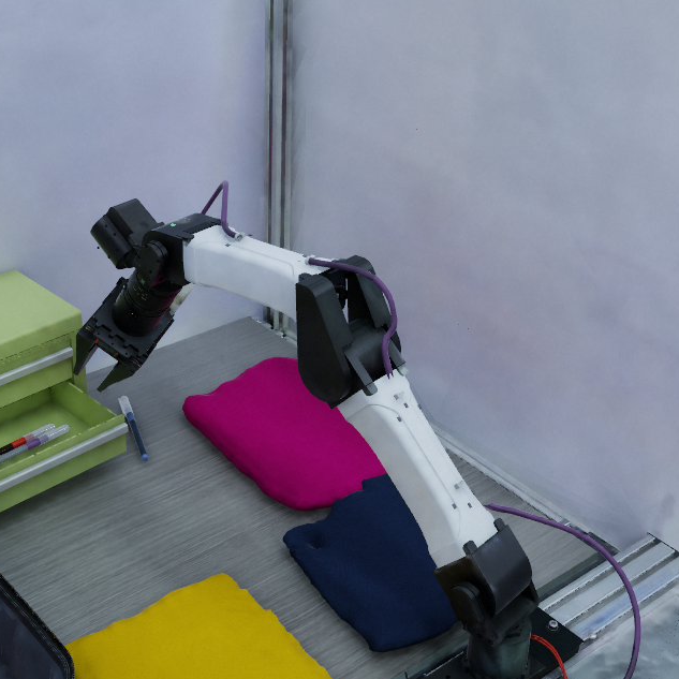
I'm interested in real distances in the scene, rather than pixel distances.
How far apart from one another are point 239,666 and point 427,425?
30.9cm

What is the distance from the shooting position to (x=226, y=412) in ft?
5.542

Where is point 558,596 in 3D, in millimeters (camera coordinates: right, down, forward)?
(248, 292, 1440)

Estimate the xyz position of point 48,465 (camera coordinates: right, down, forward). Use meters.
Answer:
(-0.342, 0.147, 1.509)

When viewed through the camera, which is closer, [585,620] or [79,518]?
[585,620]

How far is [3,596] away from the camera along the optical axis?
4.131 feet

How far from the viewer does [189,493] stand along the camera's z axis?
158.4 cm

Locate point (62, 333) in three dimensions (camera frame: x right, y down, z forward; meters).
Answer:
(-0.346, -0.008, 1.596)

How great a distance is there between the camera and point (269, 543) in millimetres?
1508

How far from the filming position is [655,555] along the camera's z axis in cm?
150.7

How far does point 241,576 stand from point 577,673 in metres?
0.389

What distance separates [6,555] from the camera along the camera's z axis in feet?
4.845

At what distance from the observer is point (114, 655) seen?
4.291ft

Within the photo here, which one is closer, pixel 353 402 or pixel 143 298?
pixel 353 402

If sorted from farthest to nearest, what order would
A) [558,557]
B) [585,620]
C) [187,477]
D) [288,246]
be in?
[288,246] → [187,477] → [558,557] → [585,620]

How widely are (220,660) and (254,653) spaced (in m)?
0.036

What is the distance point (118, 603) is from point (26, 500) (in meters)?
0.225

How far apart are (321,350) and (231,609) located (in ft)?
1.036

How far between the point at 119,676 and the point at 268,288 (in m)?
0.416

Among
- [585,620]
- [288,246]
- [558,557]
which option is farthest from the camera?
[288,246]

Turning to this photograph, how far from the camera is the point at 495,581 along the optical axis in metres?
1.246

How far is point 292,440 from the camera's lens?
64.48 inches

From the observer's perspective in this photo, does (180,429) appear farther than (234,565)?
Yes
